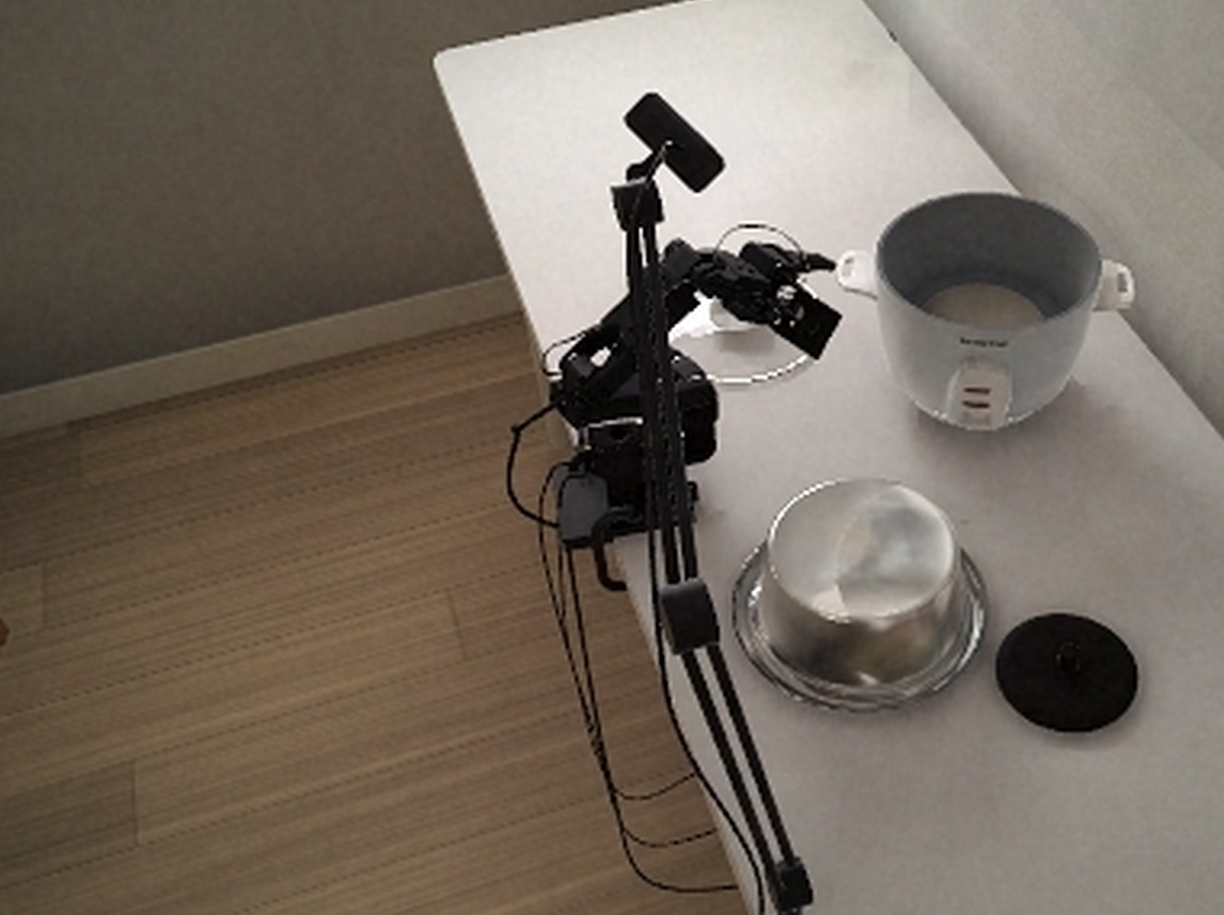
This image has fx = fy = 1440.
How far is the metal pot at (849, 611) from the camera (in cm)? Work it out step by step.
Physical size ≈ 21.0 cm
Opposite edges: (767, 536), (966, 668)
Size in the image = sqrt((966 - 767)^2 + (668 - 536)^2) = 239 px
Distance from the camera = focal length * physical size / size in the image = 1440 * 21.0 / 239 = 126.5 cm
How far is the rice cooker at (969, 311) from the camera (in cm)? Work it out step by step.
Physical size ≈ 23.6 cm
Opposite edges: (888, 369), (1085, 230)
Size in the image = sqrt((1085 - 888)^2 + (369 - 230)^2) = 241 px
Distance from the camera = focal length * physical size / size in the image = 1440 * 23.6 / 241 = 141.0 cm
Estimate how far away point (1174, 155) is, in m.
1.386
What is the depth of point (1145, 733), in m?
1.204
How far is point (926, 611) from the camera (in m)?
1.190
